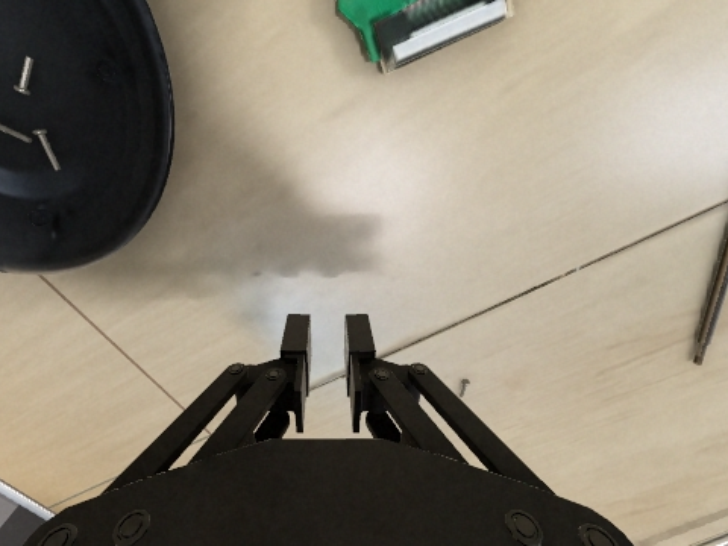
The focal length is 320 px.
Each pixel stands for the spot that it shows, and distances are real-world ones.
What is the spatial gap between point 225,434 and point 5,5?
6.51 inches

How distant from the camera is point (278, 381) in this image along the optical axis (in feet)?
0.254

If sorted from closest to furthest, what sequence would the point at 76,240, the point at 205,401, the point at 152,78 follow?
the point at 205,401
the point at 152,78
the point at 76,240

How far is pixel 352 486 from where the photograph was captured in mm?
54

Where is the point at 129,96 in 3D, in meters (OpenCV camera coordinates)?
(-0.091, -0.068, 0.111)

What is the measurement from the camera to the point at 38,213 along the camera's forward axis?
0.390 feet

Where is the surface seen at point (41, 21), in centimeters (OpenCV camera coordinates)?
(-11.7, -9.1, 10.0)

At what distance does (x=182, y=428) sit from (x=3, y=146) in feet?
0.489

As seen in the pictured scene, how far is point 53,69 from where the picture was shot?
0.346ft

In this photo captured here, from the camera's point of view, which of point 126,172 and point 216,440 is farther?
point 126,172

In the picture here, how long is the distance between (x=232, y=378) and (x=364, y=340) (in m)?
0.039

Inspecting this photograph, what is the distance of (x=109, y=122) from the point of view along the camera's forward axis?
11.5cm

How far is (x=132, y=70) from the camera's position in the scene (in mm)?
106

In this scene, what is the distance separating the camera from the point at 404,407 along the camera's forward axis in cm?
7.4

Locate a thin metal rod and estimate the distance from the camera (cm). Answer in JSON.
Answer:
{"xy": [706, 332], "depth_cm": 19.3}

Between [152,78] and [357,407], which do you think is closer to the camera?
[357,407]

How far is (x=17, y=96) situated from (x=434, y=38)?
15.9 cm

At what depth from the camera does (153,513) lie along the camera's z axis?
1.82 inches
